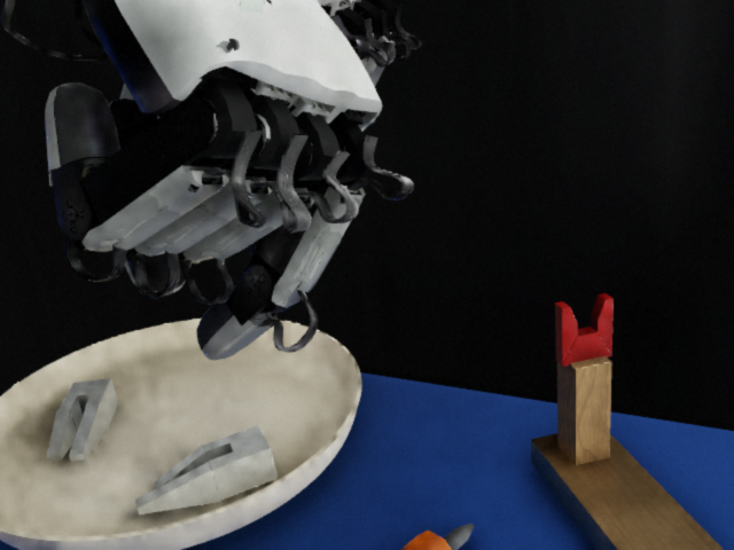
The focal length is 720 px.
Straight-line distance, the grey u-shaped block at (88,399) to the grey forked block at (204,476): 10.5 cm.
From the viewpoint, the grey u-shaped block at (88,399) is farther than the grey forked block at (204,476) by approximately 6.8 cm.
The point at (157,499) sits 30.8 cm from the camera.
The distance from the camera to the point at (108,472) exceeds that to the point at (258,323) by 7.1 cm.
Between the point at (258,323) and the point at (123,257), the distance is 6.8 cm.
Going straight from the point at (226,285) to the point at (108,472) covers 15.6 cm.
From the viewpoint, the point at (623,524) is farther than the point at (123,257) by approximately 4.0 cm.
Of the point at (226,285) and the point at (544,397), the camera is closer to the point at (226,285).
